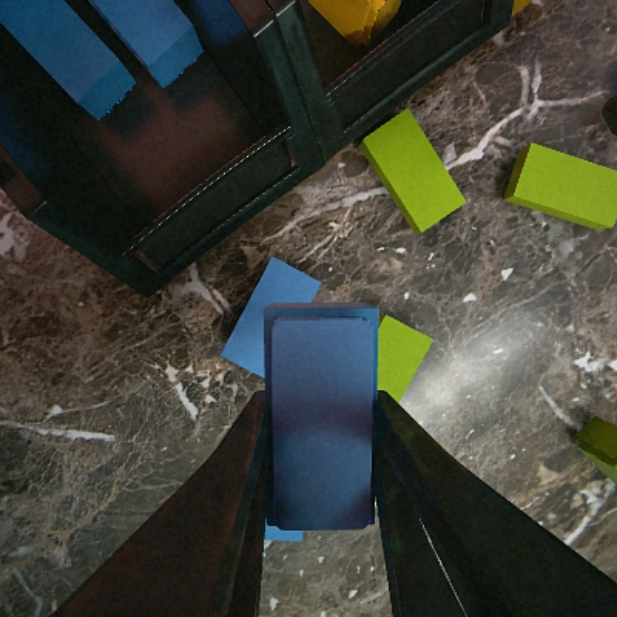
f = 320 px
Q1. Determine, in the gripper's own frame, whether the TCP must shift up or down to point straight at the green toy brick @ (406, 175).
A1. Up.

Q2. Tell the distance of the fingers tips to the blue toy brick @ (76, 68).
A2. 208 millimetres.

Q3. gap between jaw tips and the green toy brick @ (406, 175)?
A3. 149 millimetres.

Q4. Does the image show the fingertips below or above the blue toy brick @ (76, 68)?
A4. Below.

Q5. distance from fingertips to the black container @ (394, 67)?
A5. 165 millimetres.

